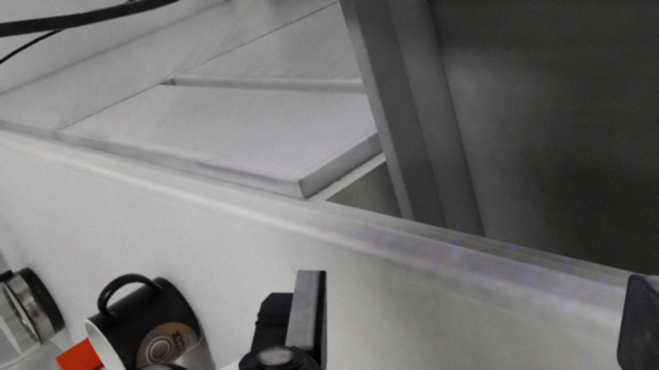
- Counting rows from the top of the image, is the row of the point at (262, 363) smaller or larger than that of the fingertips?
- The row number is larger for the point at (262, 363).
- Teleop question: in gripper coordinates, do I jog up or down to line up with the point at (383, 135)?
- The gripper should go down.
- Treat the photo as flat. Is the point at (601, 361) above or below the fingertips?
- In the photo, the point at (601, 361) is below the fingertips.
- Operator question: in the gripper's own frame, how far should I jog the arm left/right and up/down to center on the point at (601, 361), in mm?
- It's 89mm right and 97mm down.
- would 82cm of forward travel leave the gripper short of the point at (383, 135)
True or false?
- false
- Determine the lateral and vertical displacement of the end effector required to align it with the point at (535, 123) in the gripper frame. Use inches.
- Go 4.5in right and 1.4in down.
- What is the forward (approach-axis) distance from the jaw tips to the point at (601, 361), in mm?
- Around 144mm forward.
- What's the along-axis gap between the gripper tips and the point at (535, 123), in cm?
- Something like 39.0cm.
